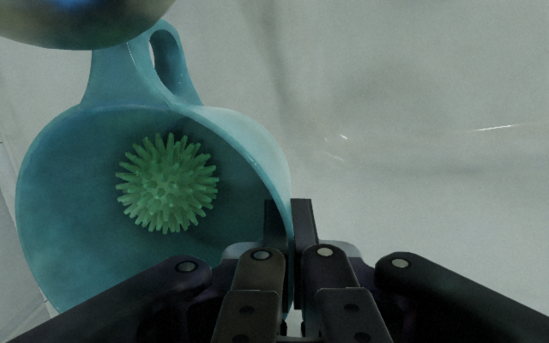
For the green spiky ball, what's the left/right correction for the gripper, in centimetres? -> left: 4.2cm
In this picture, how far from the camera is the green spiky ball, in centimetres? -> 18.4cm
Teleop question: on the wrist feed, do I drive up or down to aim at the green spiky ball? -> up
